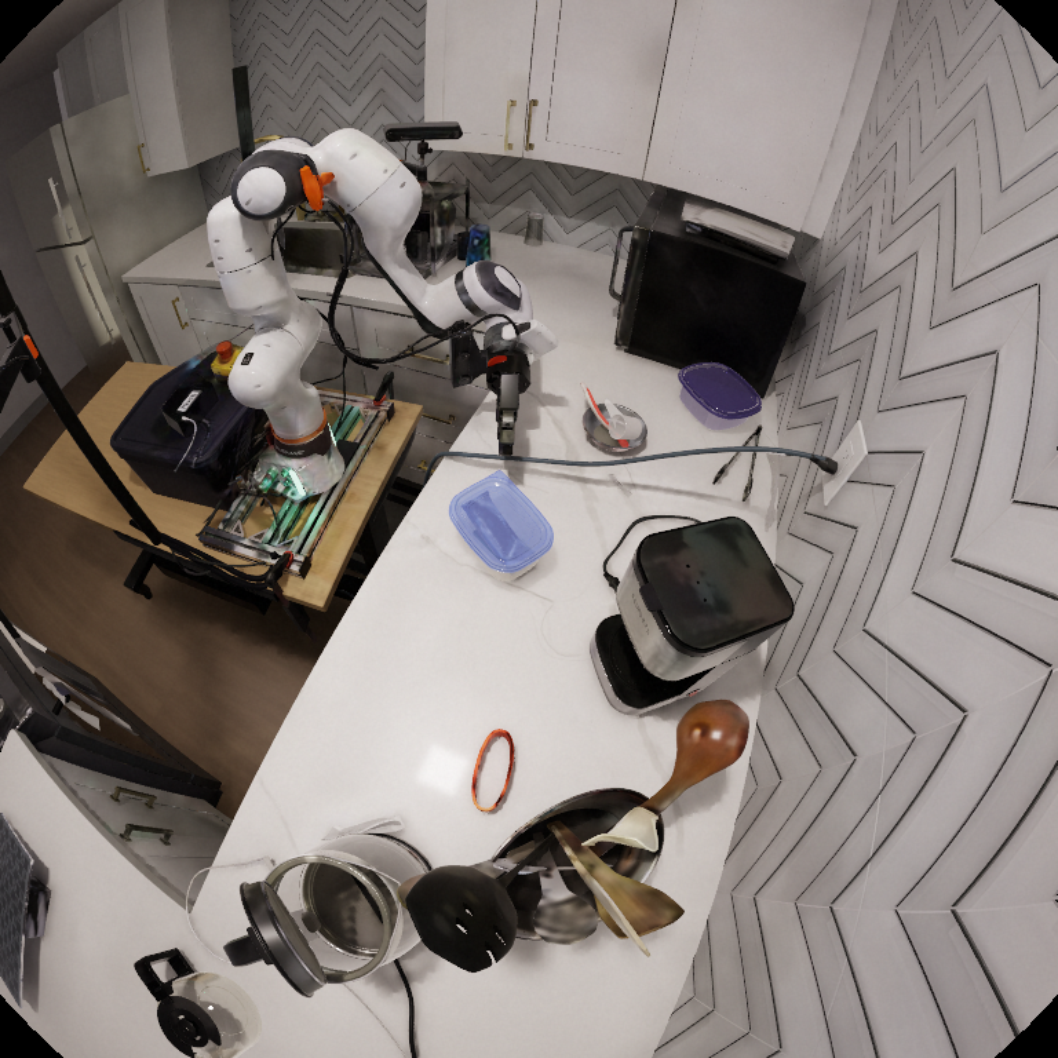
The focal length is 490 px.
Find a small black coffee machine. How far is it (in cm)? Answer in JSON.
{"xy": [723, 577], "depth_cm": 46.9}
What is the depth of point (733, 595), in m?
0.46
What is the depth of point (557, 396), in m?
1.00
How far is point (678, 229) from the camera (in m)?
0.88
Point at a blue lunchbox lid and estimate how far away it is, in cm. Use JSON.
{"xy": [509, 536], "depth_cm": 70.3}
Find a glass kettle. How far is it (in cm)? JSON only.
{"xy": [351, 920], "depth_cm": 38.6}
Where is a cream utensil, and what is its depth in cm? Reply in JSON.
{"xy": [644, 823], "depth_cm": 41.1}
